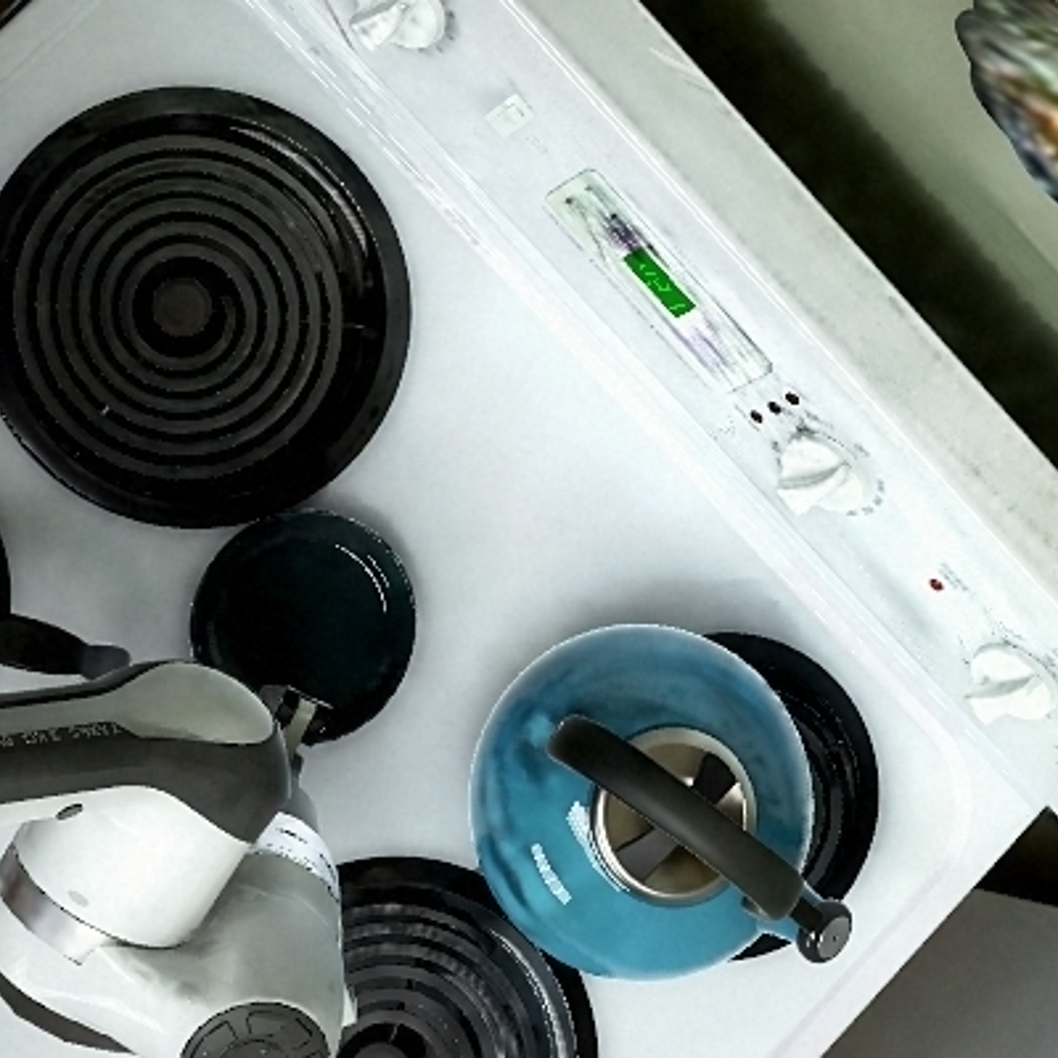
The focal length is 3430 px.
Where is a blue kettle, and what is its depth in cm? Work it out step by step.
Location: (532, 800)
Edge pixels: (592, 631), (689, 975)
Span in the image = sqrt((689 - 592)**2 + (975 - 631)**2) = 357 px
Real span ~ 19.9 cm
Distance = focal length * real span / span in the image = 3430 * 19.9 / 357 = 191.2 cm
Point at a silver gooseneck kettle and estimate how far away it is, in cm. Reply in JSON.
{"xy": [14, 633], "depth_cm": 176.8}
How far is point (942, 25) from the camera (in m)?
1.707
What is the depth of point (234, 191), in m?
1.916
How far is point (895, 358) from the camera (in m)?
1.798
